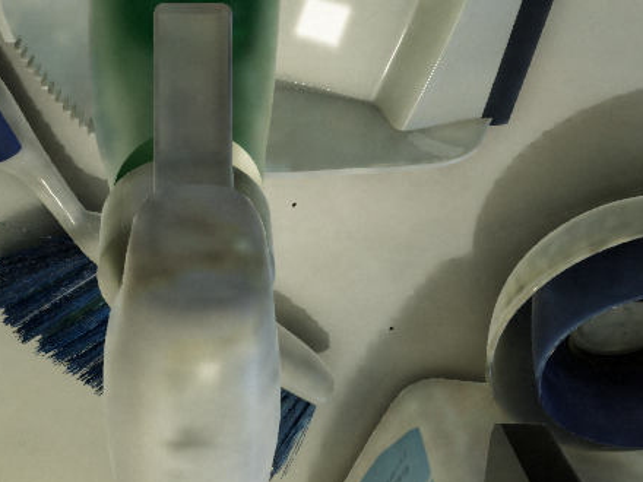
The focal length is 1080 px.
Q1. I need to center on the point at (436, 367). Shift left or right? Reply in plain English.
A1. The point at (436, 367) is positioned to the gripper's right.

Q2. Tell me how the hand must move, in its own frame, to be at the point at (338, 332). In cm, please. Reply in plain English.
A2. Measured from the fingertips in the end effector's frame, the point at (338, 332) lies 6.6 cm to the right, 15.9 cm down and 35.2 cm forward.

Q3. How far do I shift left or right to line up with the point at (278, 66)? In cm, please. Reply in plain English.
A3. The side offset from the fingertips to the point at (278, 66) works out to 2.8 cm to the right.

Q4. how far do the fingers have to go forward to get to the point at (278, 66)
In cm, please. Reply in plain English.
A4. Counting only the direction the gripper points, the point at (278, 66) is ahead of the jaw tips by 29.8 cm.

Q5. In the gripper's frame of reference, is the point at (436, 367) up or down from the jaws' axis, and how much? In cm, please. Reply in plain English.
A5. The up/down offset of the point at (436, 367) from the tool axis, in the end effector's frame, is 18.3 cm down.

